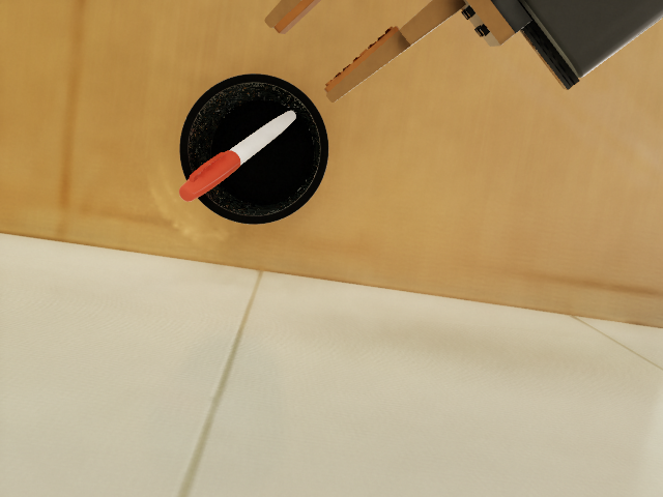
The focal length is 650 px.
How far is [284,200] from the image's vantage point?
497 millimetres

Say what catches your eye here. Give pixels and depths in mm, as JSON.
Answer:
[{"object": "red cap", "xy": [201, 181], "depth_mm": 387}, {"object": "marker", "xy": [278, 125], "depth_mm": 463}]

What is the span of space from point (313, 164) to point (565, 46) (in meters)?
0.292

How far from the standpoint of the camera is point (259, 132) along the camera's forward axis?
1.468ft

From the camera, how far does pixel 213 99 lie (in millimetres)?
413

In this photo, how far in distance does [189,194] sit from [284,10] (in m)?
0.164

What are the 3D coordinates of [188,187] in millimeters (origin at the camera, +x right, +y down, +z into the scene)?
(-84, -35, 380)

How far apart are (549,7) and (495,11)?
0.057ft

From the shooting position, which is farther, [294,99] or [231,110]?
[231,110]

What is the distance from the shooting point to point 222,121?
1.612ft

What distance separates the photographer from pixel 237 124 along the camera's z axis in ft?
1.614

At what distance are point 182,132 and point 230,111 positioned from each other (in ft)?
0.326

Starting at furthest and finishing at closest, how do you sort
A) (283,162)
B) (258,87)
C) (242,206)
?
1. (283,162)
2. (242,206)
3. (258,87)

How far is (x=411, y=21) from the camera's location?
23.3 cm

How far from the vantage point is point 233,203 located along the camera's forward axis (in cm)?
46.1

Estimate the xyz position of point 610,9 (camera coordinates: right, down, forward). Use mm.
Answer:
(91, -78, 213)

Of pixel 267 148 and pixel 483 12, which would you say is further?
pixel 267 148

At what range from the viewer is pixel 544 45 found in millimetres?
227
